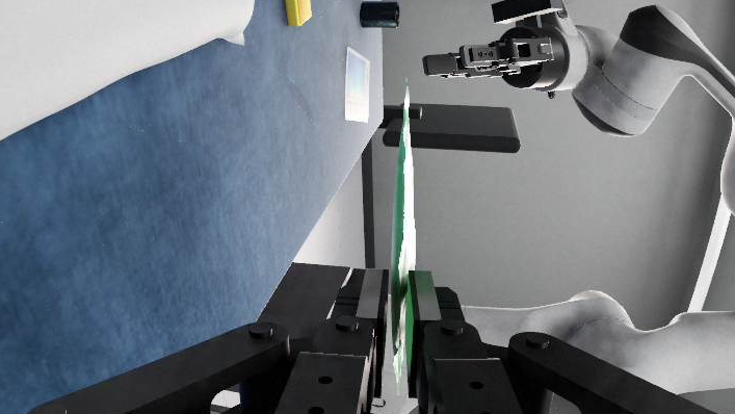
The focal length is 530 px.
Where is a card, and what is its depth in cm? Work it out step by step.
Location: (357, 67)
Edges: (356, 120), (358, 53)
Apparent span = sqrt((358 - 356)**2 + (120 - 53)**2) = 67 px
Real span ~ 9.1 cm
Depth = focal length * real span / apparent span = 530 * 9.1 / 67 = 72.0 cm
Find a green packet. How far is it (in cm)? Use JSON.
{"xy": [407, 241], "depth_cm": 15.4}
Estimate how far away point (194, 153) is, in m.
0.289
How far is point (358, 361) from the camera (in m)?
0.089
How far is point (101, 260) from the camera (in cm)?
20.9
